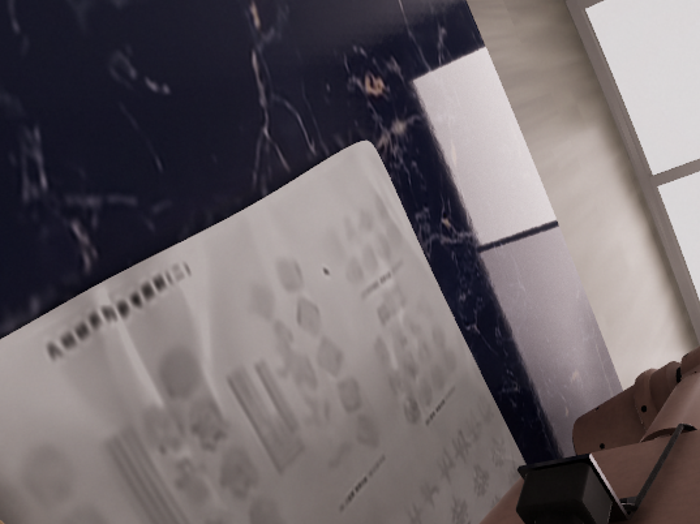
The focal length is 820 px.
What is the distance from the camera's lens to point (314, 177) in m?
0.415

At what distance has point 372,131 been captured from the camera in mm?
473

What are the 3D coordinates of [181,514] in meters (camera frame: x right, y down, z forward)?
(-0.064, 0.095, 0.295)

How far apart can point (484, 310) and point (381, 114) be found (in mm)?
141

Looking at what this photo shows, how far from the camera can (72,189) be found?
0.299 m

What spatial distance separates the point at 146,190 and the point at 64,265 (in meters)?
0.055

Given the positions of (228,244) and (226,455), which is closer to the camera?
(226,455)

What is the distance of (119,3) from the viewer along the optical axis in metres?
0.340

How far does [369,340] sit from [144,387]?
0.472 feet

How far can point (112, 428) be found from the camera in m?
0.283

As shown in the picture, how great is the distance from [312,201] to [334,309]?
0.182 ft

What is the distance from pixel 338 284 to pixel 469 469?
0.136 m

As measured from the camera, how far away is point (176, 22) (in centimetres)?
36.6

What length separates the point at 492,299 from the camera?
20.83 inches

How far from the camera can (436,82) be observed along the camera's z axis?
55.2 centimetres

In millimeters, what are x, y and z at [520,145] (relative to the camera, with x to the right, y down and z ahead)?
(136, -93, 636)

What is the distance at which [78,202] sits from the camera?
0.986 ft

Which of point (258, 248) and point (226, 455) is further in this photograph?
point (258, 248)

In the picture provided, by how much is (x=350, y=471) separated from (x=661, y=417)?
6.00 inches

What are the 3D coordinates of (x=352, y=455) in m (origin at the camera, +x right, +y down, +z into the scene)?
(0.000, 0.091, 0.378)
